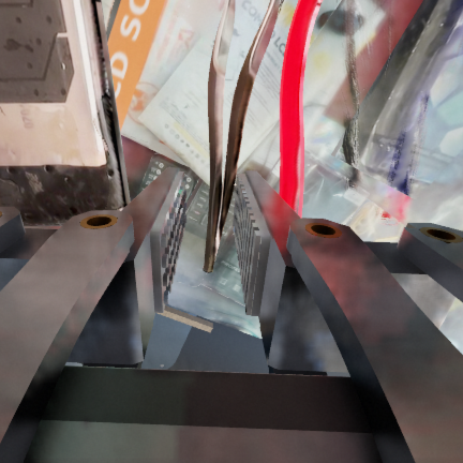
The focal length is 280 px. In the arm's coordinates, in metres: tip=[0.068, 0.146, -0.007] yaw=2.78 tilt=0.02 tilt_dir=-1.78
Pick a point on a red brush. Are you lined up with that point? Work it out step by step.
Red brush: pixel (301, 38)
Where the gripper would land: (210, 195)
Offset right in the picture ≈ 0.026 m
Offset up in the picture ≈ 0.055 m
Picture right, in the arm's axes = (cos(yaw), sin(yaw)) = (cos(2.78), sin(2.78)) = (-0.935, 0.354)
Picture up, in the arm's axes = (-sin(yaw), cos(yaw)) = (-0.354, -0.935)
Move = offset right × picture right + offset up × picture up = 0.026 × (-0.935, 0.354) + 0.055 × (-0.354, -0.935) = (-0.044, -0.042) m
Target = tip + move = (0.068, 0.146) + (-0.044, -0.042) = (0.024, 0.104) m
Length of the move = √((-0.044)² + (-0.042)²) = 0.061 m
Lined up (within 0.02 m)? 0.061 ≥ 0.02, so no
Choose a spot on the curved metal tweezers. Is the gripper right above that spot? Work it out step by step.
Curved metal tweezers: pixel (217, 86)
Where the gripper would land: (210, 195)
Offset right in the picture ≈ 0.000 m
Offset up in the picture ≈ 0.040 m
Picture right, in the arm's axes = (cos(yaw), sin(yaw)) = (cos(2.78), sin(2.78)) = (-0.935, 0.354)
Picture up, in the arm's axes = (-sin(yaw), cos(yaw)) = (-0.354, -0.935)
Move = offset right × picture right + offset up × picture up = 0.000 × (-0.935, 0.354) + 0.040 × (-0.354, -0.935) = (-0.014, -0.037) m
Target = tip + move = (0.068, 0.146) + (-0.014, -0.037) = (0.054, 0.109) m
Length of the move = √((-0.014)² + (-0.037)²) = 0.040 m
Lined up (within 0.02 m)? 0.040 ≥ 0.02, so no
